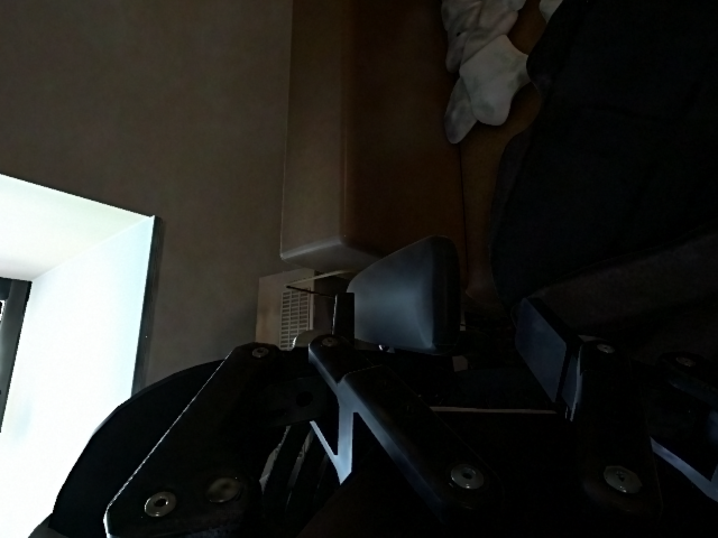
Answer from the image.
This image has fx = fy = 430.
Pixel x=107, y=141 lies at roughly 49.9 cm from the camera.
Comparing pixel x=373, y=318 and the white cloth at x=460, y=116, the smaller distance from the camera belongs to pixel x=373, y=318.
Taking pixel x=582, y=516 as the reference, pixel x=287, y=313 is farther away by 51.0 cm.
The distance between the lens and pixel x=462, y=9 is 63.5 cm.
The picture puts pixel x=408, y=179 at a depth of 52.2 cm.
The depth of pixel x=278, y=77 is 74.2 cm.
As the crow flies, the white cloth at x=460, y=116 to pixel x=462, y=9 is 17.0 cm.
